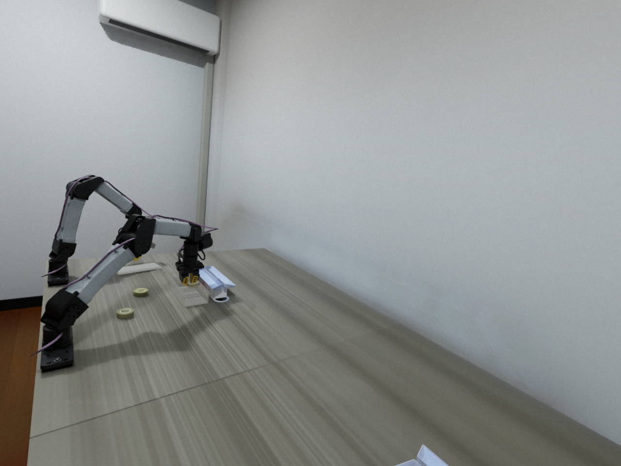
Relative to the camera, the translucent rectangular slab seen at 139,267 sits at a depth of 5.3 feet.
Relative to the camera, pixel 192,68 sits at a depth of 9.3 feet.
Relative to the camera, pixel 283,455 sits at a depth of 2.2 feet.
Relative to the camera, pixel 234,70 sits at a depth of 8.8 feet.
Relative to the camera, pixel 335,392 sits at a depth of 3.0 feet.
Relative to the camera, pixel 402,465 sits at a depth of 2.0 feet.
